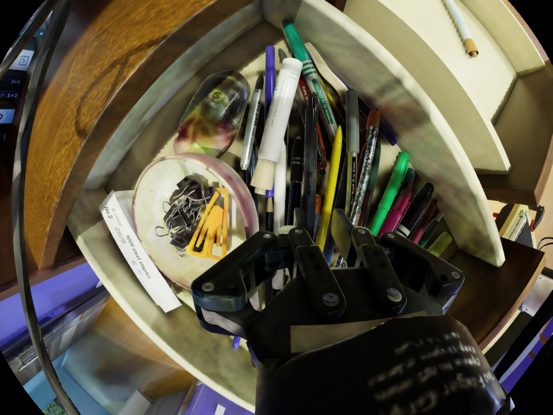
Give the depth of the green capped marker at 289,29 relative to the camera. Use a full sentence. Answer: The depth of the green capped marker at 289,29 is 14 centimetres.
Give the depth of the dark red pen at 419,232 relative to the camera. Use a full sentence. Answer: The depth of the dark red pen at 419,232 is 17 centimetres.
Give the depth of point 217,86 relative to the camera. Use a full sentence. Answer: The depth of point 217,86 is 17 centimetres.
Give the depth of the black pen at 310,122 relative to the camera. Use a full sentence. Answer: The depth of the black pen at 310,122 is 16 centimetres.
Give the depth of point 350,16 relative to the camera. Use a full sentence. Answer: The depth of point 350,16 is 15 centimetres.
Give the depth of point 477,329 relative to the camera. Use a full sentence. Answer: The depth of point 477,329 is 10 centimetres.
